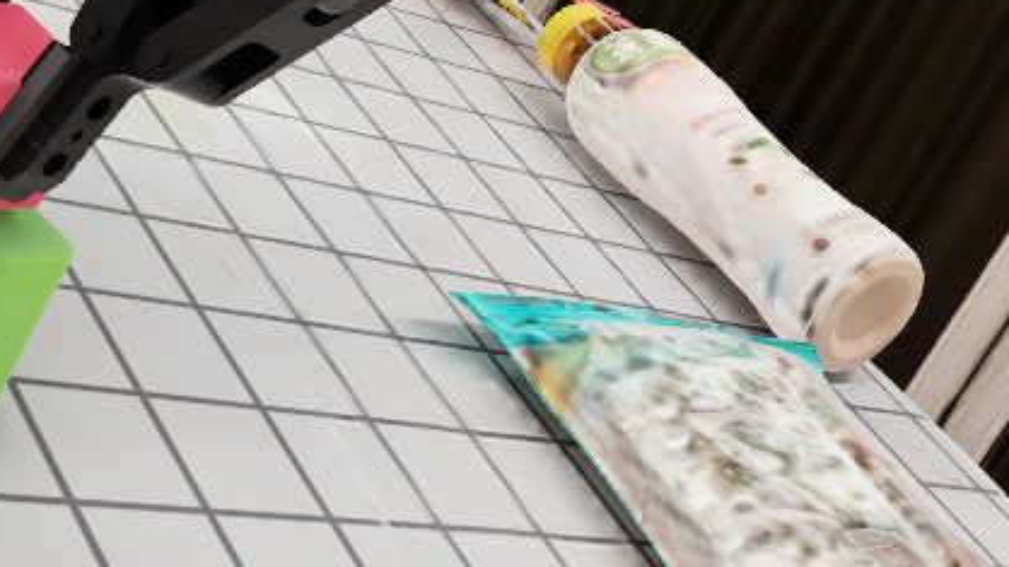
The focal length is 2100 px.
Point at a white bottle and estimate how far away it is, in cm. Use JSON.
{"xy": [829, 249], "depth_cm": 81.9}
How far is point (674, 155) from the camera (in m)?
0.874
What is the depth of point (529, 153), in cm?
89.6
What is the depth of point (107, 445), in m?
0.531
